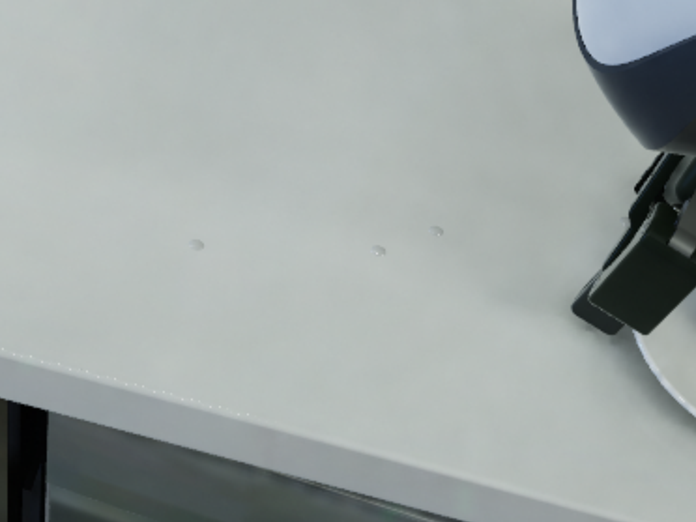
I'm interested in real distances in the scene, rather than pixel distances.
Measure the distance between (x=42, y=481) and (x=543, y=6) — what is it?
0.336 metres

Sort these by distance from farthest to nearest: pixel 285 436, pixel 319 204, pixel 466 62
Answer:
pixel 466 62 → pixel 319 204 → pixel 285 436

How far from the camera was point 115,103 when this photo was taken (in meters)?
0.761

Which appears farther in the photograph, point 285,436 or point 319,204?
point 319,204

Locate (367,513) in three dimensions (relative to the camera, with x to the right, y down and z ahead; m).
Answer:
(0.008, 0.105, 0.735)

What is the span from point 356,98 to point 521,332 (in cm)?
13.3

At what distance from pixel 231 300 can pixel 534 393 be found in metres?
0.129

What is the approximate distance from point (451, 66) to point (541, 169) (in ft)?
0.216

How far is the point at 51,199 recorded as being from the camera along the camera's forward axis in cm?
72.9

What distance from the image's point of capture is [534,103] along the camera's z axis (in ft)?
2.617

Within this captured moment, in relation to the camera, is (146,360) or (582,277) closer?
(146,360)

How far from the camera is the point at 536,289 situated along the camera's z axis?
0.743 metres

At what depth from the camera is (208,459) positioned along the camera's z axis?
28.91 inches

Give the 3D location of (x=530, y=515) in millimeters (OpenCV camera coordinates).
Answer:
(73, 102, 704)

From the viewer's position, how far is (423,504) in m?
0.716

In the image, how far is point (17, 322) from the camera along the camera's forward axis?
0.696 m

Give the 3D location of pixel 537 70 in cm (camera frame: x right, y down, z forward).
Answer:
(8.7, -8.8, 80.9)

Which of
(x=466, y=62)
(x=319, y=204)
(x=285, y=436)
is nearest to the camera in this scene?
(x=285, y=436)

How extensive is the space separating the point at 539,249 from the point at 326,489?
13.7 cm

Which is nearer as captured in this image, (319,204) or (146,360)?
(146,360)

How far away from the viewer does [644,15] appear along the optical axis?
432 mm

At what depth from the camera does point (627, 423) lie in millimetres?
715

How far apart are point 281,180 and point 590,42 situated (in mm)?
308
